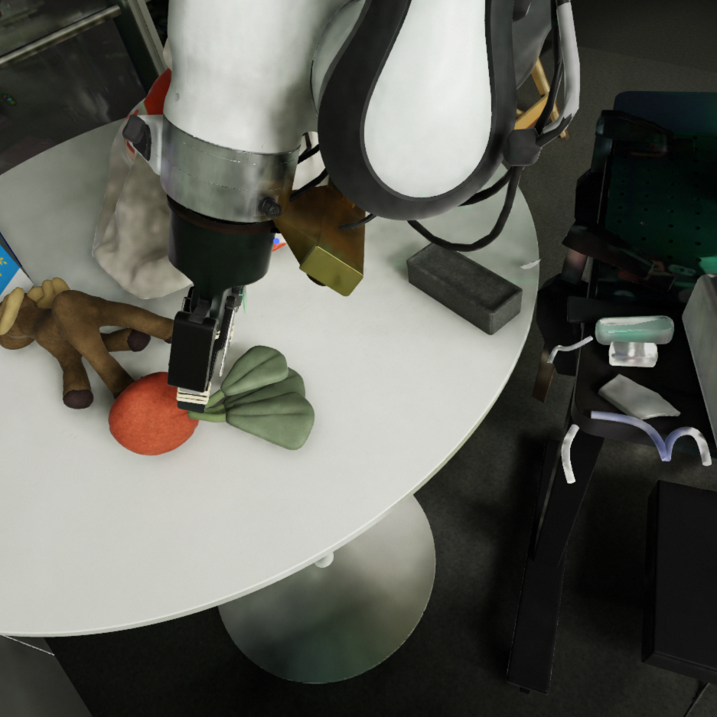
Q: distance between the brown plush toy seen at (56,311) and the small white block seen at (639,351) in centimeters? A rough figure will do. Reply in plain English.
The straight-line distance between the brown plush toy seen at (56,311) and the small white block seen at (639,351) is 55cm.
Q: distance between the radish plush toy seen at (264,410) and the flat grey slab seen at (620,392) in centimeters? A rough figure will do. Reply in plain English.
The straight-line distance between the radish plush toy seen at (264,410) and the flat grey slab seen at (620,392) is 31cm.
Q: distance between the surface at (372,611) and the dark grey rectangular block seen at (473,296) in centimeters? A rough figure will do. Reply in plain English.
The straight-line distance between the surface at (372,611) and the dark grey rectangular block seen at (473,296) is 112cm.
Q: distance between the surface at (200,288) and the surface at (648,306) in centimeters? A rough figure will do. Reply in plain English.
The straight-line distance between the surface at (200,288) and the surface at (648,306) is 41cm.
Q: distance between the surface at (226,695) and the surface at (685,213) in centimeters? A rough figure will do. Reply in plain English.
The straight-line distance between the surface at (226,695) and the surface at (685,213) is 142cm.
